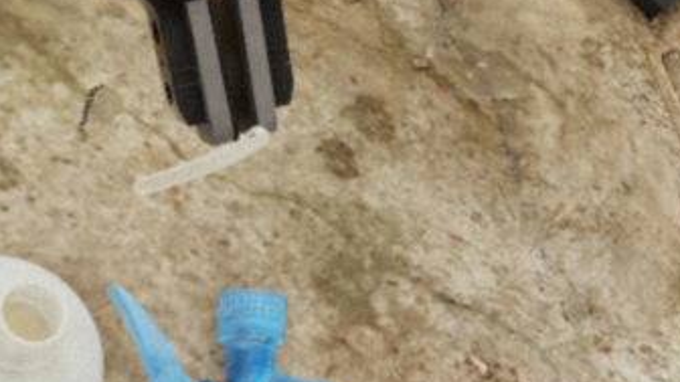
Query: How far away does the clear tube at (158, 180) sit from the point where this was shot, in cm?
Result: Somewhere near 37.9 centimetres.
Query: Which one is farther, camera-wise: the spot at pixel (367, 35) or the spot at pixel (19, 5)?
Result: I think the spot at pixel (367, 35).
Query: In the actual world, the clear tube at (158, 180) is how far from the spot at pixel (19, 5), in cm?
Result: The distance is about 22.7 centimetres.
